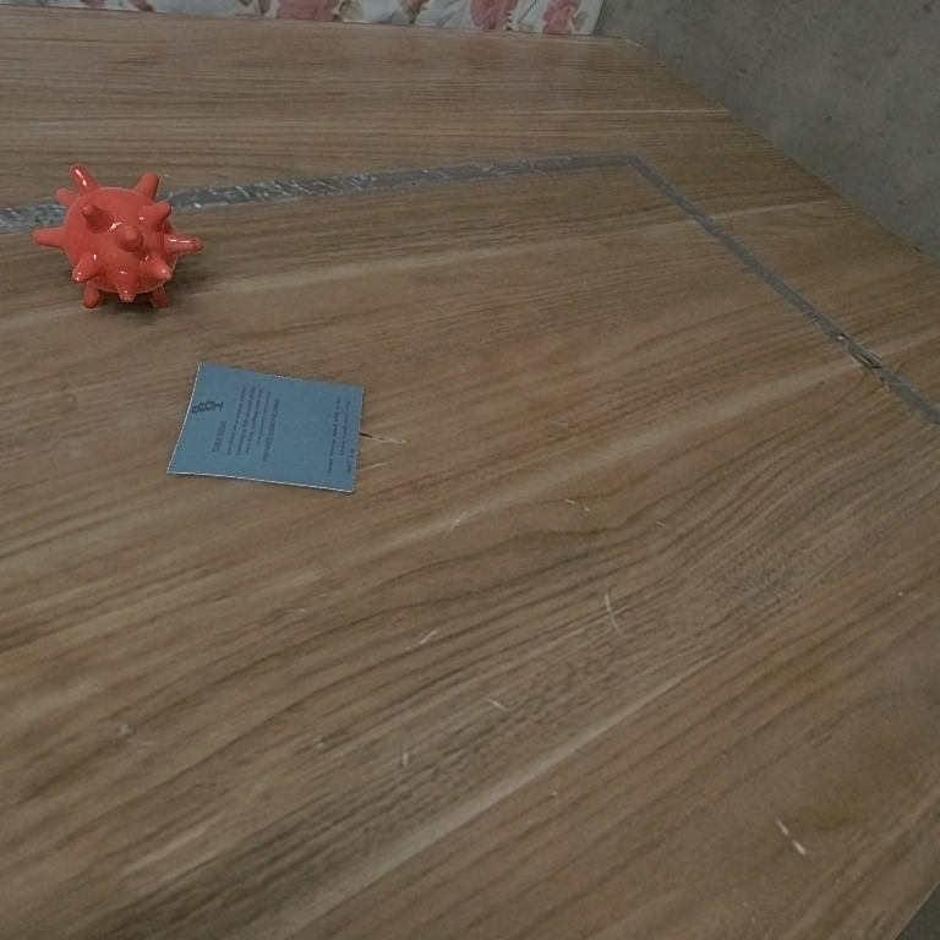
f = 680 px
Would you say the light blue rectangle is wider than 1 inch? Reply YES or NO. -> YES
